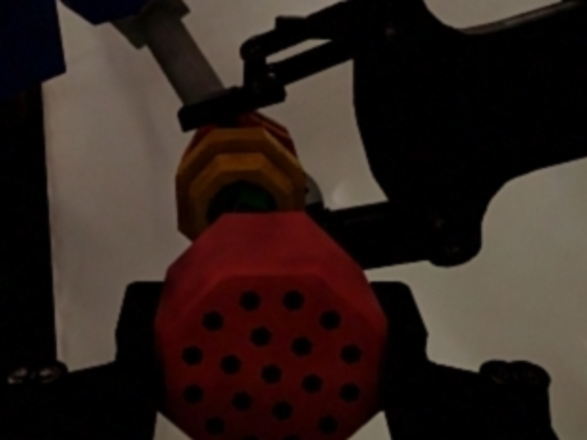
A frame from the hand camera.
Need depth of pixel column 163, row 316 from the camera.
12.9 cm.
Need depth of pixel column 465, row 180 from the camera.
22.3 cm.
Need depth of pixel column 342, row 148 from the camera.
50.1 cm.
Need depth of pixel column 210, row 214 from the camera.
19.6 cm.
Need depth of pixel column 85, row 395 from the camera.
12.3 cm.
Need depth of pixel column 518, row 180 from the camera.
45.4 cm.
